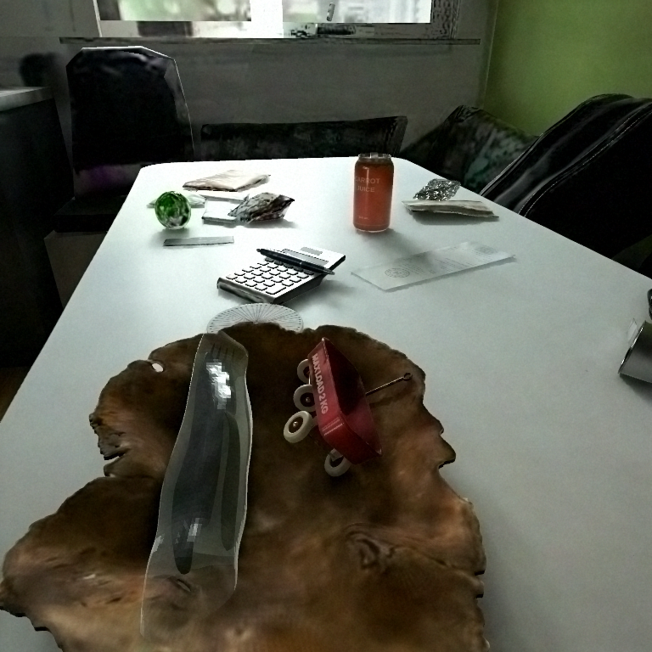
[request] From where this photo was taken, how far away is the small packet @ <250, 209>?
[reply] 88.6 centimeters.
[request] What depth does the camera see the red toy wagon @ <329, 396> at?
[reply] 31.0 centimeters.
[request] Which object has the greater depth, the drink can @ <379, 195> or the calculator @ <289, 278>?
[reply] The drink can.
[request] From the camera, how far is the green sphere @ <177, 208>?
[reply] 82.2 centimeters.
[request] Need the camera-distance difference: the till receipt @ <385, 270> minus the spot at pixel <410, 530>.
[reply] 41.6 centimeters.
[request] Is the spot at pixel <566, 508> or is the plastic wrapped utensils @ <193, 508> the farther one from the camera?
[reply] The spot at pixel <566, 508>.
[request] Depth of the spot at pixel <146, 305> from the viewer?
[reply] 58.7 centimeters.
